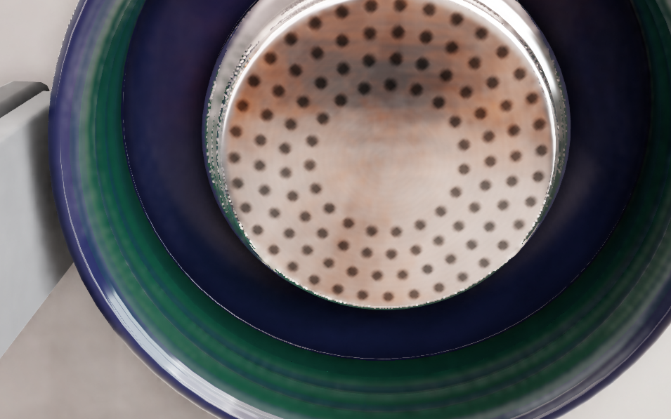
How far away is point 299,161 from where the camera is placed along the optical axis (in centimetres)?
8.8

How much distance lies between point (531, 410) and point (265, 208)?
37mm

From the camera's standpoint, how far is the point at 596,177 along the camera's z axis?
0.099 meters

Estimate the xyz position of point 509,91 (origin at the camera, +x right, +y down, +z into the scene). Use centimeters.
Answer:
(1.8, -1.2, 8.5)

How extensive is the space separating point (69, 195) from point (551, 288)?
6.0 centimetres

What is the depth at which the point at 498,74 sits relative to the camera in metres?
0.084

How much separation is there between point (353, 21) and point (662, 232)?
41mm

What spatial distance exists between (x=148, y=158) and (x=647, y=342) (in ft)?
0.199

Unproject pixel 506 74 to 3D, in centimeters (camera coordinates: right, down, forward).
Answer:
(1.8, -1.4, 8.4)

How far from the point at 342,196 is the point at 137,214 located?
0.088 ft

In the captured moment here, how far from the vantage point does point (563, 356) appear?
9.4 cm

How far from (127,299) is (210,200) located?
0.018 m

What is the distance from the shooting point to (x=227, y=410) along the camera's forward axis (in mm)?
92

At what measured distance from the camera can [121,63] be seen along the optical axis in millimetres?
93

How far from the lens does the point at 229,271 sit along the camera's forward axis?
0.343 ft

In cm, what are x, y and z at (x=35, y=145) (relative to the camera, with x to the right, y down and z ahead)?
(-3.1, -0.7, 8.5)

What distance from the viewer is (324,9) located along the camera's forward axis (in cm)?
8.2

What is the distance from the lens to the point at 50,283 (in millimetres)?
91
